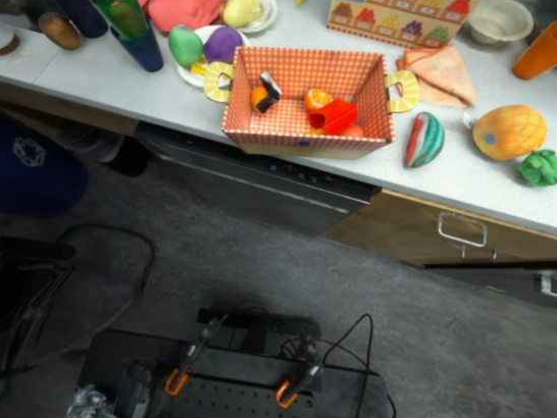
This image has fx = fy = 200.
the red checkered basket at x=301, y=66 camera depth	380 millimetres.
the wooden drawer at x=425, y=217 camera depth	490 millimetres.
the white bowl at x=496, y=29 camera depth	513 millimetres.
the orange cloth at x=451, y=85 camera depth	437 millimetres.
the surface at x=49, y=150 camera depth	1101 millimetres.
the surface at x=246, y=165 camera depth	475 millimetres.
